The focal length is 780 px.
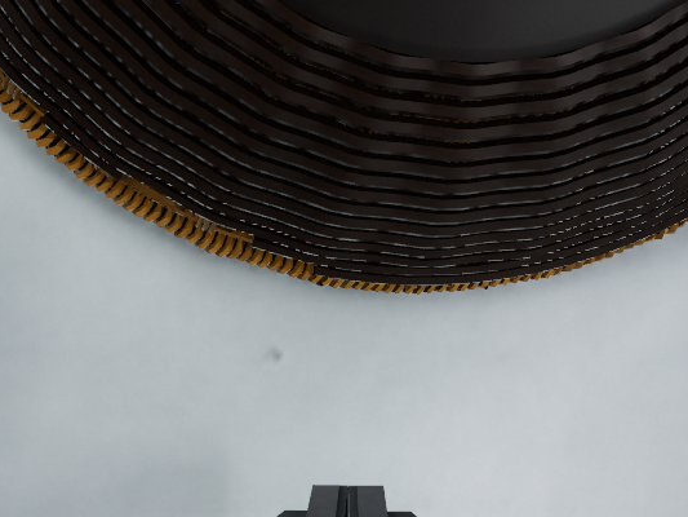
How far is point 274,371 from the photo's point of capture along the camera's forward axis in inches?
8.90

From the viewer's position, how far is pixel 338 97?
164 millimetres

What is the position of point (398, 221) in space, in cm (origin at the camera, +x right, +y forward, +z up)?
(1.3, 19.2, 0.9)

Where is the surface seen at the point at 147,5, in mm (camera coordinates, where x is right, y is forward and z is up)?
(-40, 162, 52)

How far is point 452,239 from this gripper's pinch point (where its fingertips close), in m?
0.083

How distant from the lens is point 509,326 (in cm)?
22.9

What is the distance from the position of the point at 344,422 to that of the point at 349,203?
0.073m

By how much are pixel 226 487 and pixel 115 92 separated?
0.381 ft

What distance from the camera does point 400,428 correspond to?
22.8cm

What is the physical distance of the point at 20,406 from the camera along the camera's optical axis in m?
0.223

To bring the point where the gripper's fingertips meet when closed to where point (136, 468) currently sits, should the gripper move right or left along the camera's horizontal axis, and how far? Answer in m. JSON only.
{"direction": "left", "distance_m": 0.060}

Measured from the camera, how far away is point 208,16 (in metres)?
0.155

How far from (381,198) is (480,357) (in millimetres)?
71

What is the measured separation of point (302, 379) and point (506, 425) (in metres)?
0.062

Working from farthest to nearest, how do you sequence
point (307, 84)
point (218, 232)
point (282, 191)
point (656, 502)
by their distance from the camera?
point (656, 502) > point (218, 232) > point (282, 191) > point (307, 84)

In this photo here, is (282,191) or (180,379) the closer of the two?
(282,191)

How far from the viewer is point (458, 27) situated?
0.152 m

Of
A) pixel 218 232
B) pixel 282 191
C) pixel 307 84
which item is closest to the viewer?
pixel 307 84

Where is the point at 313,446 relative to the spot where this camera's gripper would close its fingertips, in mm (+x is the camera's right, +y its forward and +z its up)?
(-10, 83, -1)

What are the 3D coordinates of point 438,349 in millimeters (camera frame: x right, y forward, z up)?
(28, 228, -27)

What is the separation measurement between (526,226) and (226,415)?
0.101m

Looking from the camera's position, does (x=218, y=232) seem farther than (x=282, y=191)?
Yes

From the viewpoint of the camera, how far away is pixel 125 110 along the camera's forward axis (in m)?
0.177

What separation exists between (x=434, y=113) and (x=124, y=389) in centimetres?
12.3

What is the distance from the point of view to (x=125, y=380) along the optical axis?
22.4 centimetres
